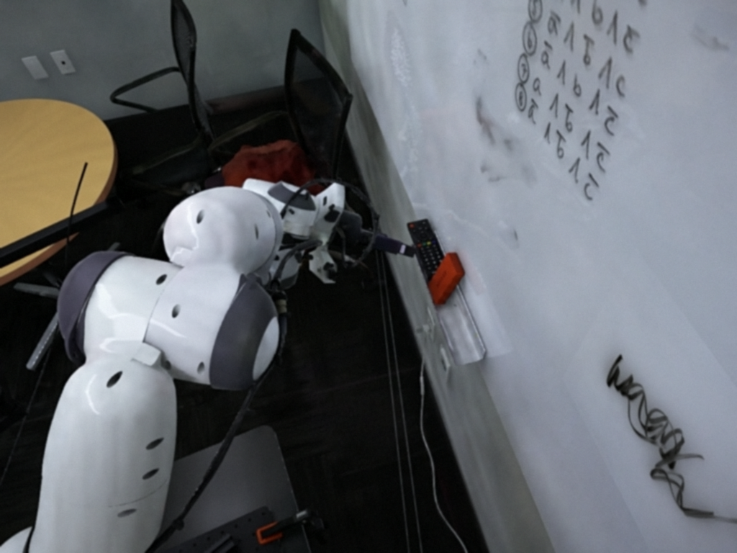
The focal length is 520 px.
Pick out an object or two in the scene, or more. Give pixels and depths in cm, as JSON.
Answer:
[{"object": "orange eraser", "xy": [450, 281], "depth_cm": 102.2}, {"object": "chair", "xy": [313, 93], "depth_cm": 169.4}, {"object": "metal marker tray", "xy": [468, 345], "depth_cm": 103.6}, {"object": "black remote control", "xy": [433, 253], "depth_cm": 113.4}]

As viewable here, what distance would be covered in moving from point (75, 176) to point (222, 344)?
1512mm

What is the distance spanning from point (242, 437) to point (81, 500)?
0.616 meters

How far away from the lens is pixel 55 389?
2.068 meters

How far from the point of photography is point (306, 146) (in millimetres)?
2018

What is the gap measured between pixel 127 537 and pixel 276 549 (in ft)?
1.645

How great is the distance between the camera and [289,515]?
3.118 ft

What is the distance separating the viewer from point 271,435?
1040mm

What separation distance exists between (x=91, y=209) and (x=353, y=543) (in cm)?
131.9

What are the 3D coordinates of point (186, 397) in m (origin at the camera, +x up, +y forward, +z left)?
(-0.467, 2.010, 0.700)

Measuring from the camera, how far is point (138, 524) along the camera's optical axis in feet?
1.560

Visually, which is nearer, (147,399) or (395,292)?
(147,399)

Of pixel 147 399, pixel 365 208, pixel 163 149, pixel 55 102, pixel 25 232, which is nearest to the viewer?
pixel 147 399

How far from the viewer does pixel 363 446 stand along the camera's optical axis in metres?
1.857

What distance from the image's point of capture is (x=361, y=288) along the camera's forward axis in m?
2.254

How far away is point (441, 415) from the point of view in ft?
5.953

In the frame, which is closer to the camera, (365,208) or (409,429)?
(409,429)

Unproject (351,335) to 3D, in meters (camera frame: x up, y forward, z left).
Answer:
(-0.241, 2.122, 0.069)
